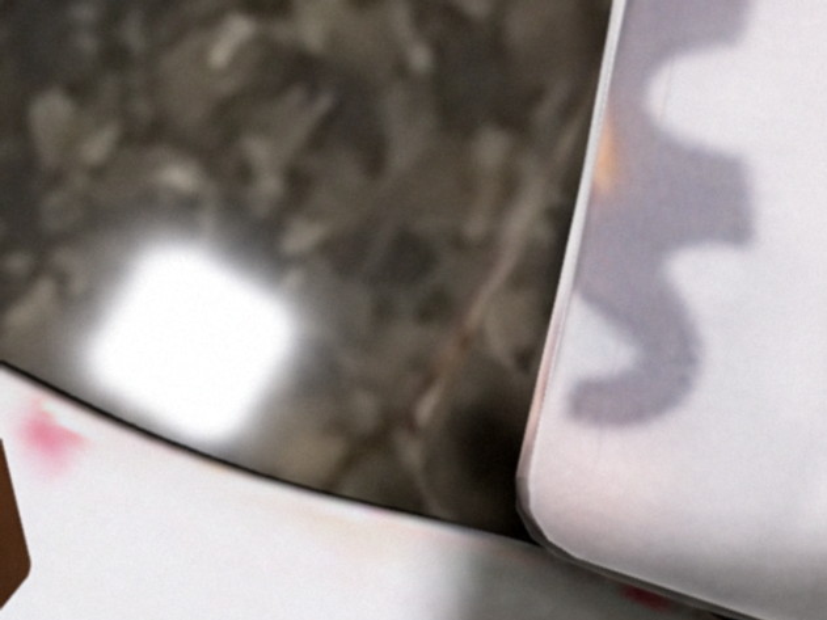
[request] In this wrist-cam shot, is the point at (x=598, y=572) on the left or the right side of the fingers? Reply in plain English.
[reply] Should be right.
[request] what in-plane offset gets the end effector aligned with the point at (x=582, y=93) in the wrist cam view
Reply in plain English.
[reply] About 0.8 cm to the right and 1.7 cm up.
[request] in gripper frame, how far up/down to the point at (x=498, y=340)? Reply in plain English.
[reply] The gripper's vertical error to the point at (x=498, y=340), expressed in its own frame, is 1.7 cm down.
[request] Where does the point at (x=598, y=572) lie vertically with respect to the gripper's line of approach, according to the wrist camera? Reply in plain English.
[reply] Should be 4.7 cm down.
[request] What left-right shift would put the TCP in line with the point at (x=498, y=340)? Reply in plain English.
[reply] Roughly 0.4 cm to the left for the point at (x=498, y=340).
